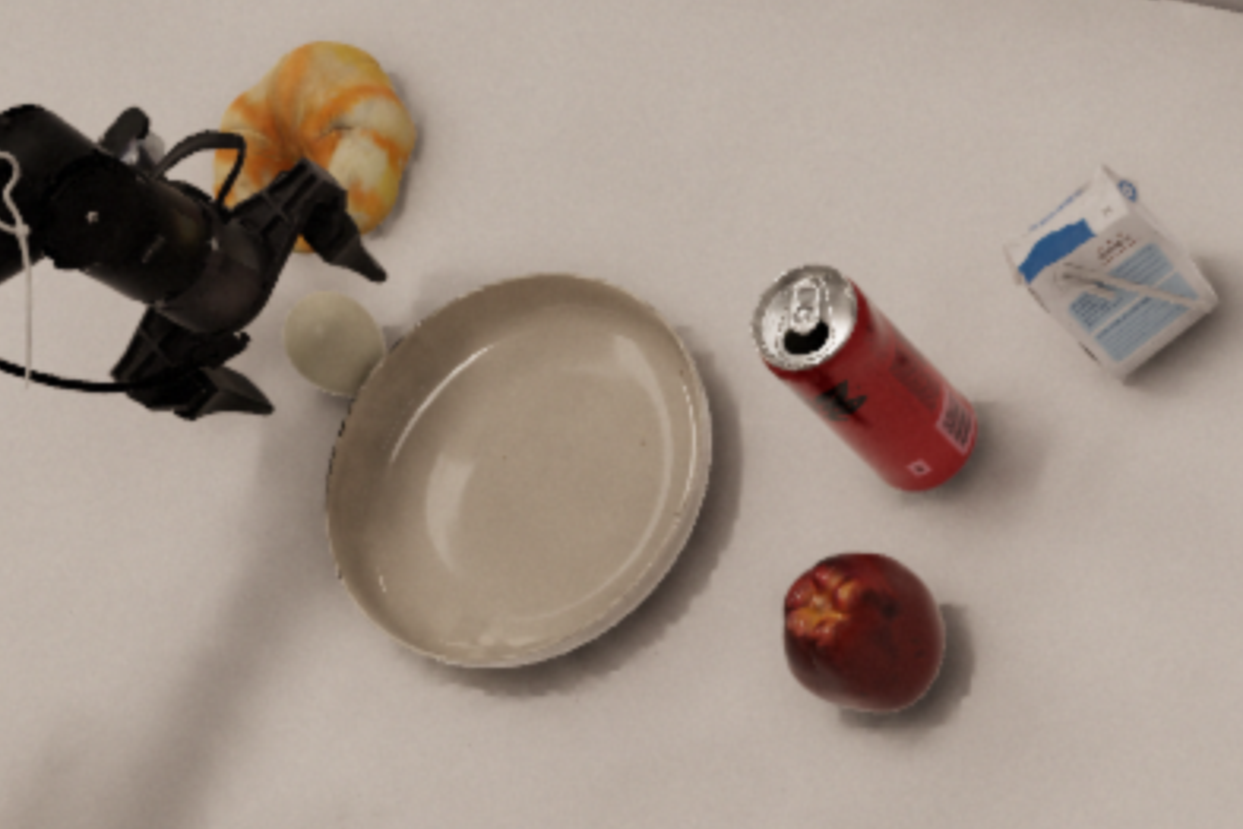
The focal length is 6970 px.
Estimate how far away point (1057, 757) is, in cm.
325.2
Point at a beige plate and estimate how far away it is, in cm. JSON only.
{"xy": [517, 482], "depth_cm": 343.9}
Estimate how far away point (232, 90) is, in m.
3.628
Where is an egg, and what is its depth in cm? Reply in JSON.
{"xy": [327, 355], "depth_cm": 347.4}
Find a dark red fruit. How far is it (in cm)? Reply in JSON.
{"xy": [884, 631], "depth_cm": 324.9}
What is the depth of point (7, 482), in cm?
357.0
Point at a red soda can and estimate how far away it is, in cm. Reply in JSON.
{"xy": [893, 428], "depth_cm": 328.8}
